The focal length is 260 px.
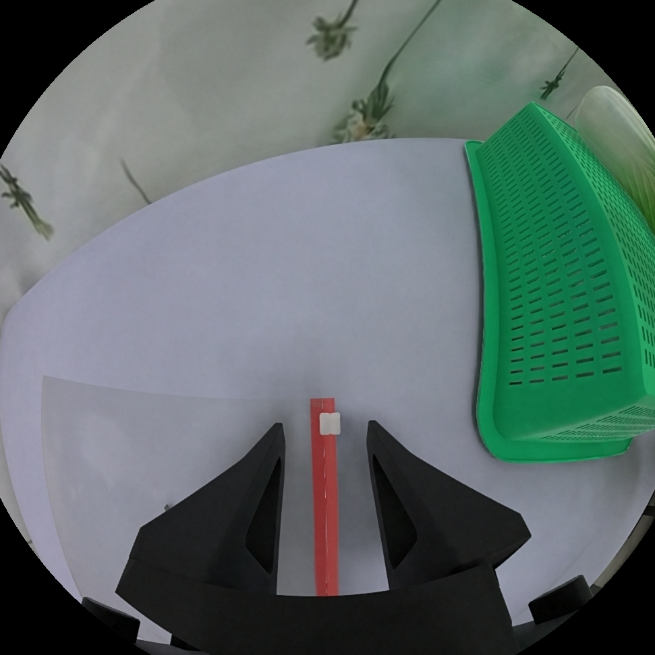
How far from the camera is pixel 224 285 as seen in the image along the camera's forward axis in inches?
6.29

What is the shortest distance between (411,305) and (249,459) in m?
0.13

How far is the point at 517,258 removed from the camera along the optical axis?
0.14m

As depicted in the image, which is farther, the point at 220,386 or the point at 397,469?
the point at 220,386

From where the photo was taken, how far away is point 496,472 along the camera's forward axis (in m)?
0.13

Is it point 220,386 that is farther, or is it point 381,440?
point 220,386

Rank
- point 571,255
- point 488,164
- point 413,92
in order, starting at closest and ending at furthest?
point 571,255 → point 413,92 → point 488,164

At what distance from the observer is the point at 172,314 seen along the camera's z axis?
15.3 cm

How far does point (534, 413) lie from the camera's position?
0.10 meters

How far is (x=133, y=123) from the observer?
0.381ft

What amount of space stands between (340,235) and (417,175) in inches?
4.25

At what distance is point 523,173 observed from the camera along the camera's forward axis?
143 mm

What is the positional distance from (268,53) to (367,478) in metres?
0.29

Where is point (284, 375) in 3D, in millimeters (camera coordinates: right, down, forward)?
(-25, 27, 144)

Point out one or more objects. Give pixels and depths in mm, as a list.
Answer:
- green plastic basket (547, 161): 114 mm

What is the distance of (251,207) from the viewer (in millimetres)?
180

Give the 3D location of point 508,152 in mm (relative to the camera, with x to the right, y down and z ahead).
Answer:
(168, -165, 159)

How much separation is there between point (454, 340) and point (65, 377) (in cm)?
30.7
